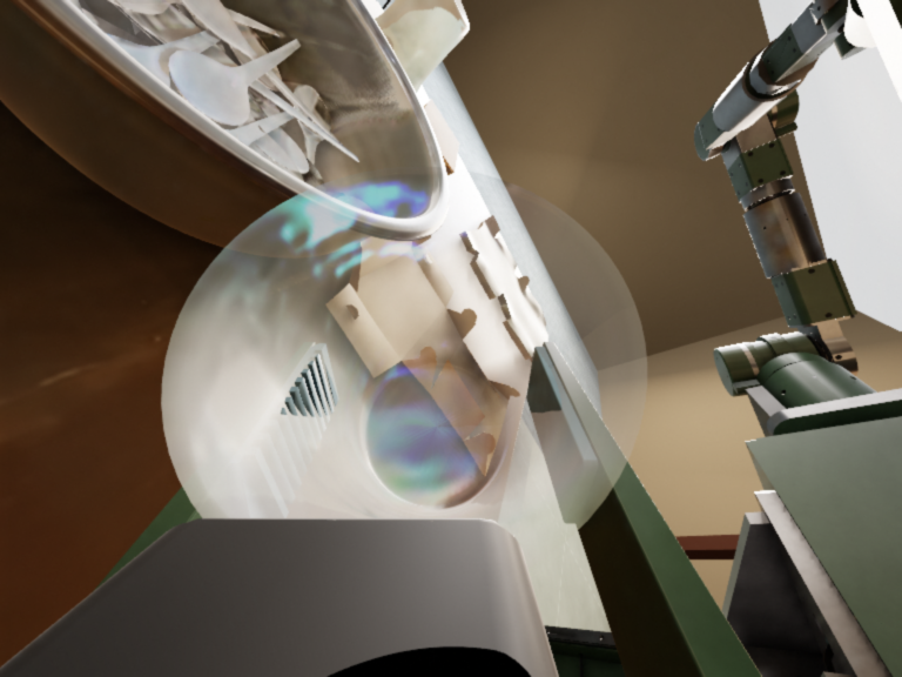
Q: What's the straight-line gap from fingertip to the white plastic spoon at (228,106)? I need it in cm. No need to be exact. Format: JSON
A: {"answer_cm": 24}
